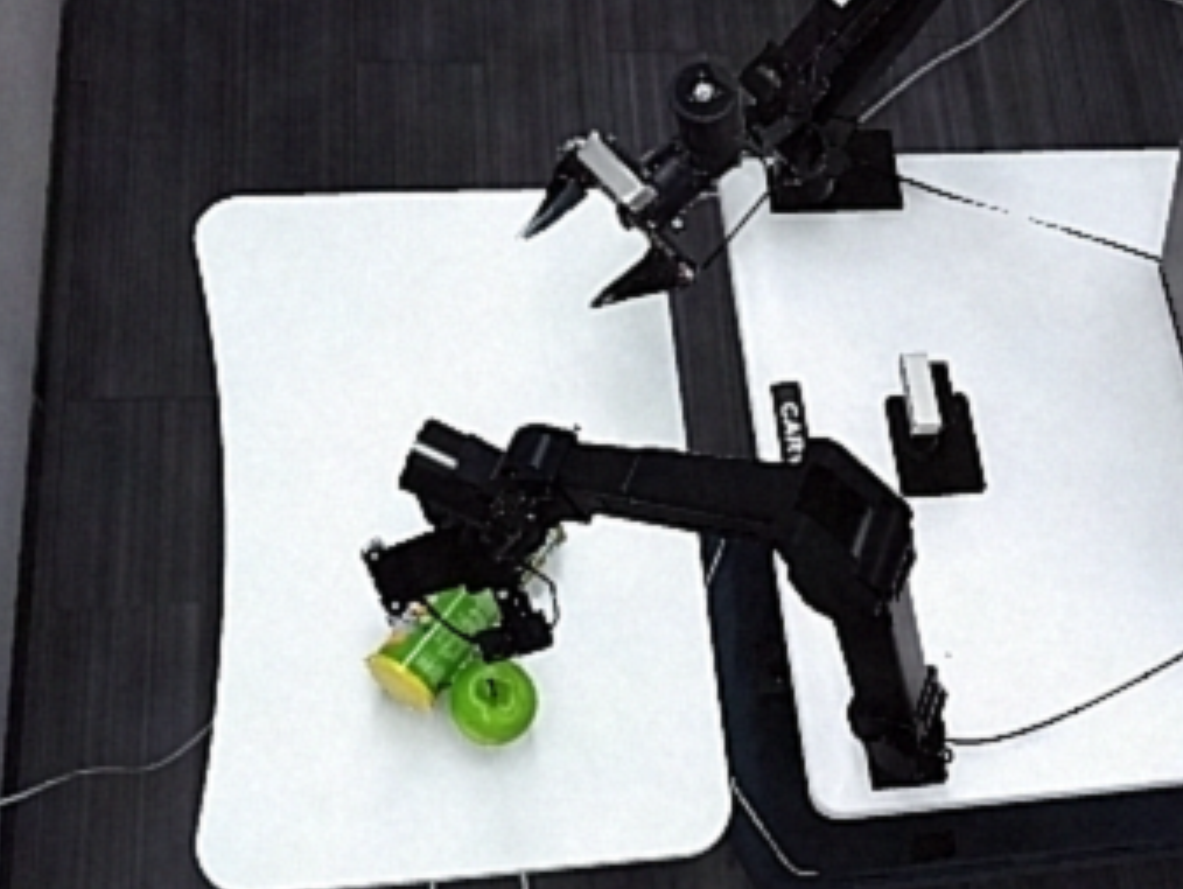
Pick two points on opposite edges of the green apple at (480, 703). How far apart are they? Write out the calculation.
Actual size ≈ 7.8 cm
Endpoints: (448, 703), (538, 703)
Size in pixels = 538 - 448 = 90 px
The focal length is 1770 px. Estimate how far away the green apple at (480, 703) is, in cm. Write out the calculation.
Depth = focal length * actual size / size in pixels = 1770 * 7.8 / 90 = 153.4 cm
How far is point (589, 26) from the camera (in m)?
2.789
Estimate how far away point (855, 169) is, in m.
1.814
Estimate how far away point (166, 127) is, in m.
2.587
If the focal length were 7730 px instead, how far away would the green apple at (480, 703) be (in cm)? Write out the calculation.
Depth = focal length * actual size / size in pixels = 7730 * 7.8 / 90 = 669.9 cm
